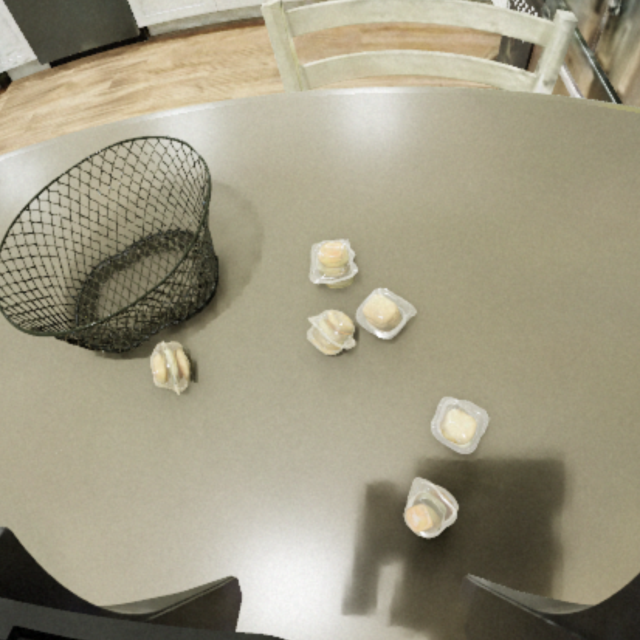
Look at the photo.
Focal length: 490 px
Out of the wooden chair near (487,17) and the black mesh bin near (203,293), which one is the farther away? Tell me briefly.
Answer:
The wooden chair is the farther one.
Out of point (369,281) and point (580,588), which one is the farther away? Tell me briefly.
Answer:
Point (369,281) is the farther one.
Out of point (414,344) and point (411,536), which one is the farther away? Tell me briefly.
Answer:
Point (414,344) is the farther one.
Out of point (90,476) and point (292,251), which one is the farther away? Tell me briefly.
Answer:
Point (292,251) is the farther one.
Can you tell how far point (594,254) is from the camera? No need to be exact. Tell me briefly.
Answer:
Looks like 43 centimeters.
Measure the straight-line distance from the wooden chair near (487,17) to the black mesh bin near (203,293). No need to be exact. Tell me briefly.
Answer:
59 centimeters
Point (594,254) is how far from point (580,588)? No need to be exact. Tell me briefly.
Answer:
Straight line: 31 centimeters.
